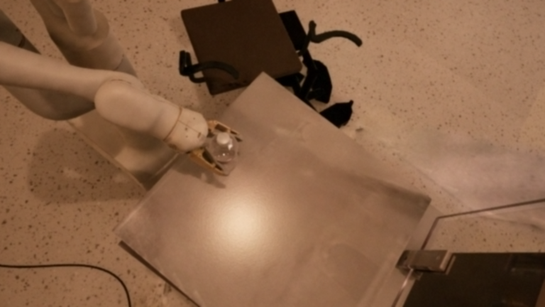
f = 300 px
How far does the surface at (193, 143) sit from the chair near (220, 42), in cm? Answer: 86.1cm
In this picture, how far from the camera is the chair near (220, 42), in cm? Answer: 134.6cm
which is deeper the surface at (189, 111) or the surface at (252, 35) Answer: the surface at (252, 35)
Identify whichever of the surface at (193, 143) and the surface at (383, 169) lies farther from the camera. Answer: the surface at (383, 169)
